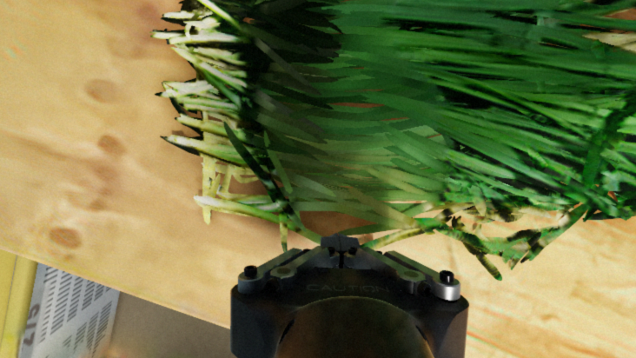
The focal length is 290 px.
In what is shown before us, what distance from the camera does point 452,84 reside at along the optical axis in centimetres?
19.5

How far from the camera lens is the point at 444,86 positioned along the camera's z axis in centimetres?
19.8

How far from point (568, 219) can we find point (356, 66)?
0.647ft

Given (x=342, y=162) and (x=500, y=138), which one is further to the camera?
(x=342, y=162)

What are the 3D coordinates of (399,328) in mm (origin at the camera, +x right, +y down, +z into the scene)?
(21, 39, 77)

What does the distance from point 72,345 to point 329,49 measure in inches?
37.72

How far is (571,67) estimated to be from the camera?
0.199 m

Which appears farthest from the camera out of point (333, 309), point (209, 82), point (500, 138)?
point (209, 82)

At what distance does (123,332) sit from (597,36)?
3.993 feet

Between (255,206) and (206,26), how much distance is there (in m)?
0.131

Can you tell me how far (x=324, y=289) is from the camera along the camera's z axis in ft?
0.387

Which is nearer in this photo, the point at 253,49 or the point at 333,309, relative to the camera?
the point at 333,309

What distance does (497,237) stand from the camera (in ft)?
0.742

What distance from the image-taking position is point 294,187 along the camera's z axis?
223 millimetres

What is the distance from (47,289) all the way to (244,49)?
710 mm

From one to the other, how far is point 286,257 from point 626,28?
284mm

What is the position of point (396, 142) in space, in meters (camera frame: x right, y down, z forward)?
(0.057, -0.026, 0.213)

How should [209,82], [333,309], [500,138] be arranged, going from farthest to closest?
[209,82], [500,138], [333,309]

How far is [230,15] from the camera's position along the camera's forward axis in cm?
18.9

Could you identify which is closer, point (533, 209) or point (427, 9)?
point (427, 9)

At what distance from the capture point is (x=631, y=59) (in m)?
0.204

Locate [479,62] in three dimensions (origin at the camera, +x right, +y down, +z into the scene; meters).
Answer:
(0.111, -0.081, 0.201)

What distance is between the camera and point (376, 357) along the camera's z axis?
6.3cm
